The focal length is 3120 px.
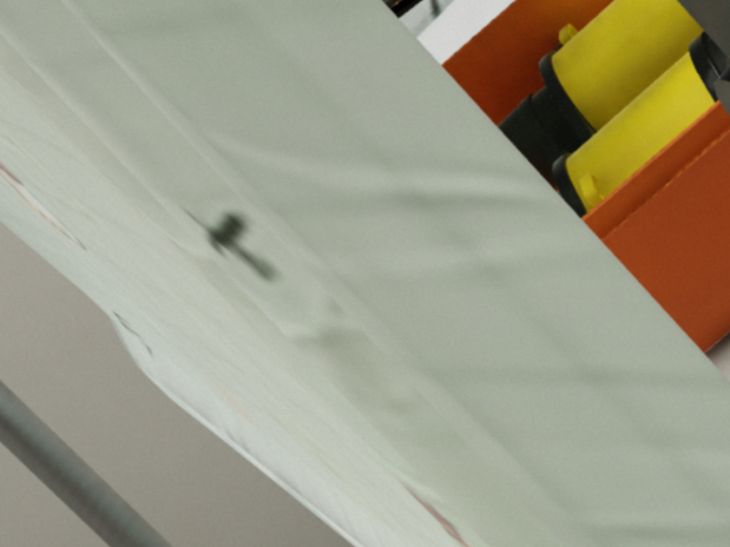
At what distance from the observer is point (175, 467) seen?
2.395 meters

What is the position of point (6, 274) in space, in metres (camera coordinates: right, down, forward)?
(-0.267, 0.000, 2.321)

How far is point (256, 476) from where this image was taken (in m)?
2.420

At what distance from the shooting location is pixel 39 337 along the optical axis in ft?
7.674

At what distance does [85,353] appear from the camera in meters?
2.354

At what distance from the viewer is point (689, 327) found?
91.5 cm

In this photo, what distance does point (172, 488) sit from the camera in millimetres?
2398

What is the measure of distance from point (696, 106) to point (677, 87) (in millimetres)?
10

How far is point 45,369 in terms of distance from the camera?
7.694ft

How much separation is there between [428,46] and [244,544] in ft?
3.970

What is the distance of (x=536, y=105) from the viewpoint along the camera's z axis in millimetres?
1033

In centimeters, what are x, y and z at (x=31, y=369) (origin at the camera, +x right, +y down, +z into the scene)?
(-25.0, 7.2, 234.2)

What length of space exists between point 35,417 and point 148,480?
3.503 feet

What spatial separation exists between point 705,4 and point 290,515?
5.645 ft

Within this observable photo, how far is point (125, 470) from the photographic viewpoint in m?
2.382

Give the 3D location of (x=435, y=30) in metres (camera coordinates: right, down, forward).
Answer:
(0.029, -0.099, 1.269)
